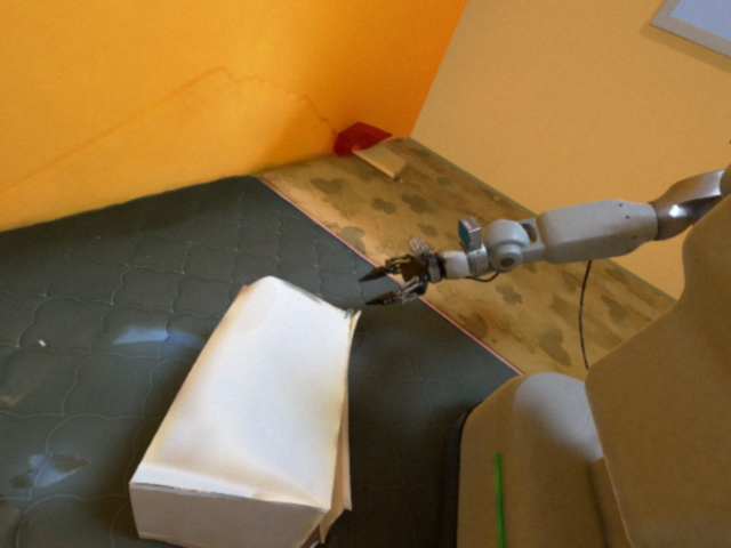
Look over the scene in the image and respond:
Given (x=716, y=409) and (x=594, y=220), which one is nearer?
(x=716, y=409)

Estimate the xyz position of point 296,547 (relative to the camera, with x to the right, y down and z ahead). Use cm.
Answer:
(-9.1, 36.1, 45.9)

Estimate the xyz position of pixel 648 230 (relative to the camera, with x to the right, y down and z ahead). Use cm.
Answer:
(48.9, -7.6, 60.2)

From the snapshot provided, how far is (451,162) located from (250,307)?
1924 millimetres

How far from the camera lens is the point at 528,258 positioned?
2.187 feet

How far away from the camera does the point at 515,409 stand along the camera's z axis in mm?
567

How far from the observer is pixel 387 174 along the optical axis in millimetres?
1546

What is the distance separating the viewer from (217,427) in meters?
0.394

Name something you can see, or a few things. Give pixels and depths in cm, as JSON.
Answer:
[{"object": "flat tan slab", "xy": [387, 163], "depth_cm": 162.4}, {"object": "cardboard box", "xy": [260, 396], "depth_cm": 43.1}]

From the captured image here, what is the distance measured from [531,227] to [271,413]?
58.3 cm

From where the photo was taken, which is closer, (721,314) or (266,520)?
(721,314)

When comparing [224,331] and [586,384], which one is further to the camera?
[224,331]

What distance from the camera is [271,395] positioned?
0.437 metres

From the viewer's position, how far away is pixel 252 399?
42.6cm

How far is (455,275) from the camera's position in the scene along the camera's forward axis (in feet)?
2.235

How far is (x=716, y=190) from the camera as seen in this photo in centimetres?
56.9

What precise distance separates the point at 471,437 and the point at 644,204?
519 millimetres

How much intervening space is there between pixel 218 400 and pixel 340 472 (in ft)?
0.546
